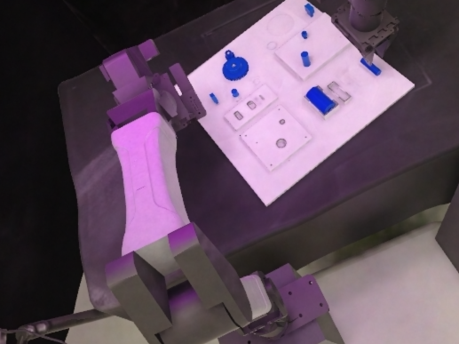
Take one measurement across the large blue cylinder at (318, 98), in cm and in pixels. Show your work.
Actual size ≈ 6.1 cm
Endpoints: (309, 89), (330, 110)
Size in pixels = √((330 - 309)² + (110 - 89)²) = 30 px
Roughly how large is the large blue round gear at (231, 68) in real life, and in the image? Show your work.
Actual size ≈ 6.4 cm
Endpoints: (221, 68), (248, 68)
Size in pixels = 248 - 221 = 27 px
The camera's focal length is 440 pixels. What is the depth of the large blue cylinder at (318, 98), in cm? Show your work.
Depth = focal length · actual size / size in pixels = 440 · 6.1 / 30 = 89.5 cm
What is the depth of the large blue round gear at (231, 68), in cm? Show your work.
Depth = focal length · actual size / size in pixels = 440 · 6.4 / 27 = 104.3 cm
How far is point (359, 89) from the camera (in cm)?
90.7
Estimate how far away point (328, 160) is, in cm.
86.4
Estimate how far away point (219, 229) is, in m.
0.861
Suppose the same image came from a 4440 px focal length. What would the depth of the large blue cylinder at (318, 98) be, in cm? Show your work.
Depth = focal length · actual size / size in pixels = 4440 · 6.1 / 30 = 902.8 cm
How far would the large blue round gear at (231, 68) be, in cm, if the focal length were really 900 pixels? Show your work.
Depth = focal length · actual size / size in pixels = 900 · 6.4 / 27 = 213.3 cm
